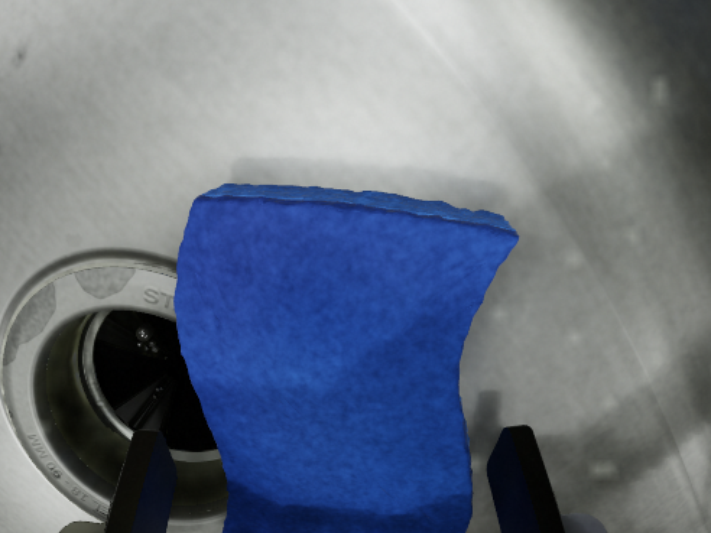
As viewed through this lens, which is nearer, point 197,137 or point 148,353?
point 197,137

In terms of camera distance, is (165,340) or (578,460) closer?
(578,460)

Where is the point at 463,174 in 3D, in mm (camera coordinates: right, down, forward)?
(27, -23, 112)

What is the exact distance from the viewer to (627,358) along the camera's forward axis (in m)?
0.13

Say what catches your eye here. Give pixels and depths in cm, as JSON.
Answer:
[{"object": "blue sponge", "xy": [356, 467], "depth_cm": 11.2}]

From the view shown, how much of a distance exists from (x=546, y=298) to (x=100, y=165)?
129 mm

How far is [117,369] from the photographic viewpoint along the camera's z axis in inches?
7.43

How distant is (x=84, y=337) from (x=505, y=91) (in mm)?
177

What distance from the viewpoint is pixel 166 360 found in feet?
0.64

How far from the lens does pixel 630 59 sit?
3.50 inches

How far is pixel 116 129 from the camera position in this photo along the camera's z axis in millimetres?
111

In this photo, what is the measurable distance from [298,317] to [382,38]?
6.7cm

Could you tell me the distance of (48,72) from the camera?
0.341 feet

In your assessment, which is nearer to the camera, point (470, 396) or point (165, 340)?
point (470, 396)

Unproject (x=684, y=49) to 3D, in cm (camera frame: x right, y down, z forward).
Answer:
(7.3, -4.7, 7.8)

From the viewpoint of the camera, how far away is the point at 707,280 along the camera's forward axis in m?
0.11

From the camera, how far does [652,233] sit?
110 millimetres

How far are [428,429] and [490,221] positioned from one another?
50 millimetres
